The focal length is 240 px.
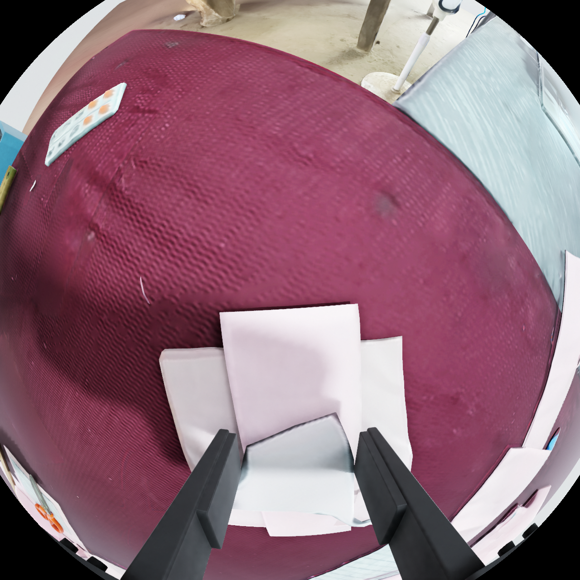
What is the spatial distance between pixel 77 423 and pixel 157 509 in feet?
0.29

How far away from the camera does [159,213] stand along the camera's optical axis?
103 mm

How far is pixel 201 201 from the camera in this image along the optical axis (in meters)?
0.10

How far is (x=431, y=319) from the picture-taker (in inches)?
4.04

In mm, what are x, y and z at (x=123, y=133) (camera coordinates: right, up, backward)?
(-107, 101, -102)

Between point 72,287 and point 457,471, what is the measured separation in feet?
0.94

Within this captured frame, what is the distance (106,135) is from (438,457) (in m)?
0.30

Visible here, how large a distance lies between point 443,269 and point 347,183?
6.4cm

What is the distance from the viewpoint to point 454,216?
0.10 meters

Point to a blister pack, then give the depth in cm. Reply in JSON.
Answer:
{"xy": [96, 107], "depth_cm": 9.8}

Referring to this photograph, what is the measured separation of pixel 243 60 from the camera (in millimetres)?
101

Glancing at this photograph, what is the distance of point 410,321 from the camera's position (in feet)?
0.34

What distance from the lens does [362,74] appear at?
0.91 metres

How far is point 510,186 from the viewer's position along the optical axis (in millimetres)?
101

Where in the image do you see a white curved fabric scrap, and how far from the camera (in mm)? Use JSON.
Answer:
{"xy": [301, 470], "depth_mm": 76}

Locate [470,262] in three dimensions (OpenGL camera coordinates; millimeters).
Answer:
(98, 15, -102)
